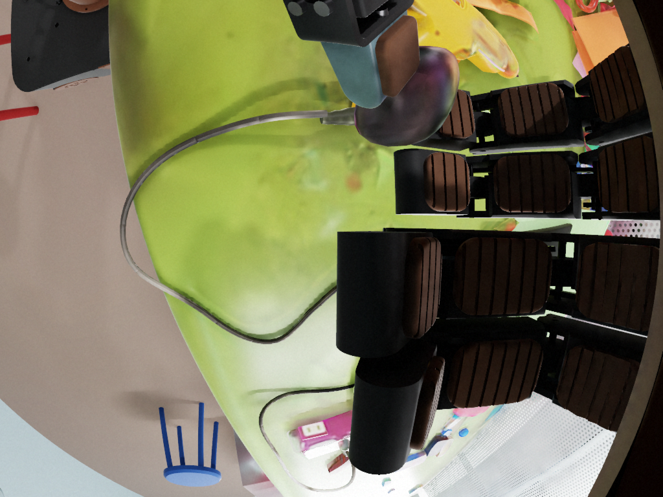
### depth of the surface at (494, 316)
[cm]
About 6 cm.

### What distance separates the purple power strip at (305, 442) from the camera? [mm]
About 336 mm.

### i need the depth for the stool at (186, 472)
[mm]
About 1107 mm.

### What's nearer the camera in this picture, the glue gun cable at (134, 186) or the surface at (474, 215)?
The surface at (474, 215).

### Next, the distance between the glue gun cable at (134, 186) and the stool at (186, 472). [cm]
About 165 cm.

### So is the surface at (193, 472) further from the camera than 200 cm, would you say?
No.

